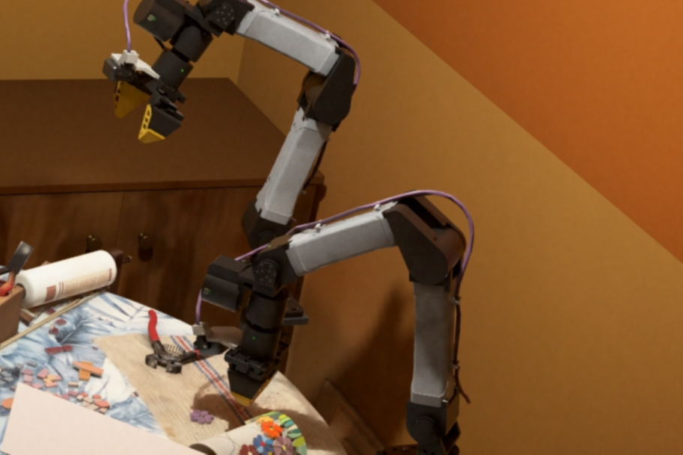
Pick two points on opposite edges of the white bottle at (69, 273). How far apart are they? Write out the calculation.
Physical size ≈ 6.0 cm
Edges: (65, 260), (75, 294)
Apparent size = √((75 - 65)² + (294 - 260)²) = 35 px
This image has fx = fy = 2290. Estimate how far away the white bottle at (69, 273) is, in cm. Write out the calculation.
Distance = focal length · physical size / apparent size = 2290 · 6.0 / 35 = 392.6 cm
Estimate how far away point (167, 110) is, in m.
3.65
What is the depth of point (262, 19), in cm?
367.9
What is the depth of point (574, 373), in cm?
393.5
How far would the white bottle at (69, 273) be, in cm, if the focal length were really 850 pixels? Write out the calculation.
Distance = focal length · physical size / apparent size = 850 · 6.0 / 35 = 145.7 cm
